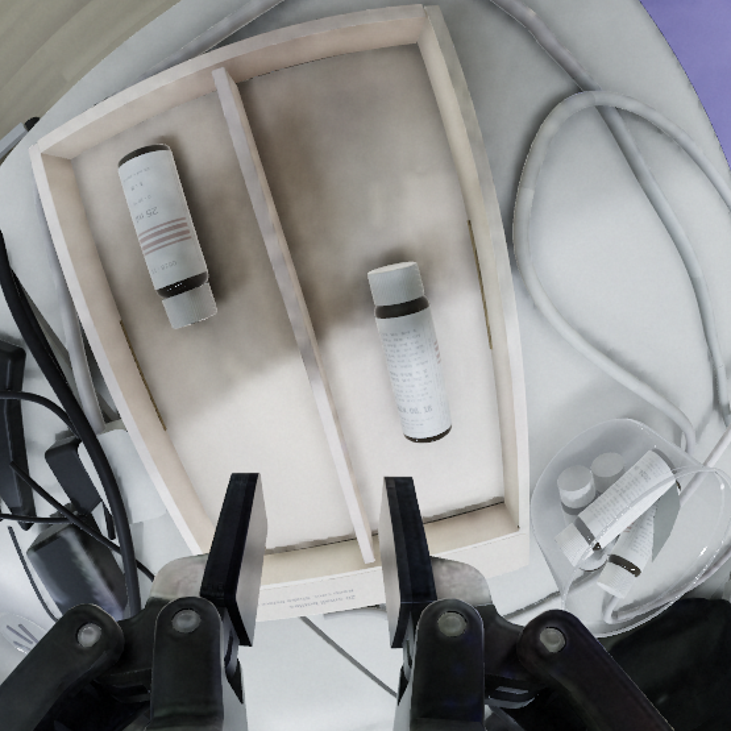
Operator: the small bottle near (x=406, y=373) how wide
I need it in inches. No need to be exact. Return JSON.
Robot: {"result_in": 1}
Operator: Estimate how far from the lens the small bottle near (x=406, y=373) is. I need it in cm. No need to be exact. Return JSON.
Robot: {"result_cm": 17}
